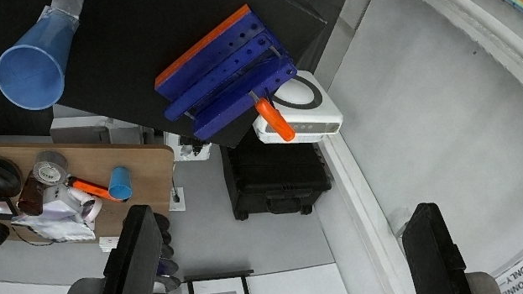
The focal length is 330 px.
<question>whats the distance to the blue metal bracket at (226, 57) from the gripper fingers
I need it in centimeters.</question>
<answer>Around 40 centimeters.</answer>
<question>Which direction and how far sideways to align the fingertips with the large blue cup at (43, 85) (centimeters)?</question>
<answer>30 centimeters left.</answer>
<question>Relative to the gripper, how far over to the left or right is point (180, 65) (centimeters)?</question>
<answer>13 centimeters left.</answer>
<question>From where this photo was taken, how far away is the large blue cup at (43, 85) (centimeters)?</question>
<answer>Around 35 centimeters.</answer>
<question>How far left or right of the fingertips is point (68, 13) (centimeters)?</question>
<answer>29 centimeters left.</answer>
